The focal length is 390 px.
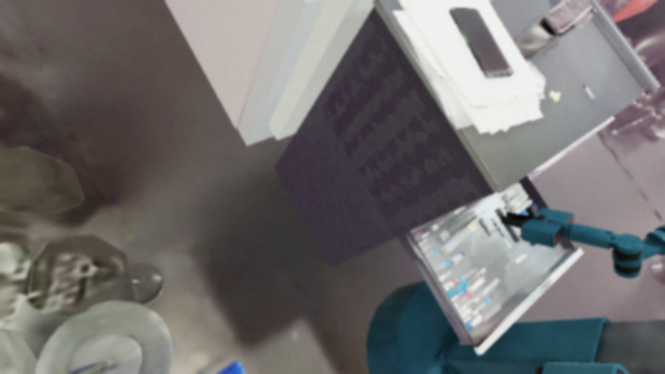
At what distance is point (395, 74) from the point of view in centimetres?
83.2

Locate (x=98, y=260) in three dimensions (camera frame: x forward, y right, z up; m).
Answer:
(1.172, -0.707, -0.221)

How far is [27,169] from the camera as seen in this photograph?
1172mm

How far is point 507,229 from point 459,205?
0.574 m

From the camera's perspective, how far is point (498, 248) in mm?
1267

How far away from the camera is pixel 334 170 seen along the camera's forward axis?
118.6 cm

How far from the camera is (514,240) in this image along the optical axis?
4.244ft

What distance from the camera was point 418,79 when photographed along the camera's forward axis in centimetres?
78.7

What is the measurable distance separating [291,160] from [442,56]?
0.749 metres

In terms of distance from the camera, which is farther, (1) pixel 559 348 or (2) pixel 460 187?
(1) pixel 559 348

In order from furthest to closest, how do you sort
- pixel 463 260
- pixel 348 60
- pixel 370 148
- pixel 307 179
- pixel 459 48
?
pixel 307 179, pixel 463 260, pixel 370 148, pixel 348 60, pixel 459 48

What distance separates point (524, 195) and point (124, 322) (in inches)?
52.24

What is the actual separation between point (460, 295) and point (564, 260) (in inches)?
16.33

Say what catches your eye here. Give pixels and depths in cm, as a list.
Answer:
- open tool drawer (538,278): 124.1 cm
- black phone (469,22): 81.8 cm

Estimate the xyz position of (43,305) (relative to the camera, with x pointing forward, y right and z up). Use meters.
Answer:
(1.102, -0.819, -0.337)

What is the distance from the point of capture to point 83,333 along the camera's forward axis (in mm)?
1005

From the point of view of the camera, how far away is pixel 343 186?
1.178 meters

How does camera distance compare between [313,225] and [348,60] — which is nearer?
[348,60]
